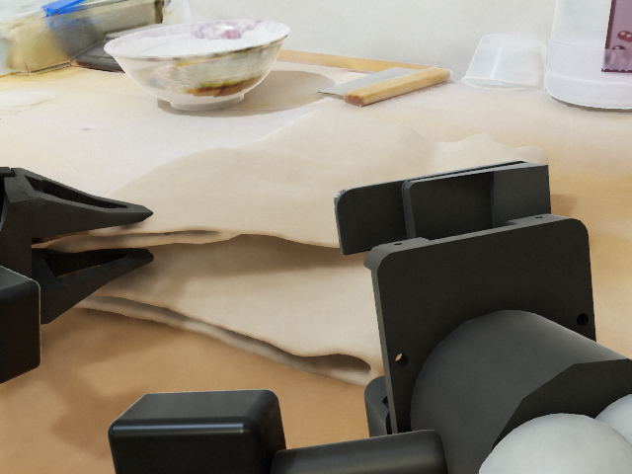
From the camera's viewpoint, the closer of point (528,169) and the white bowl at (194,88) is point (528,169).
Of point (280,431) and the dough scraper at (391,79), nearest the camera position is point (280,431).
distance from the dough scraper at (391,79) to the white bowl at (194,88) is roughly 24.0 centimeters
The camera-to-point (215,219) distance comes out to 39.8 centimeters.
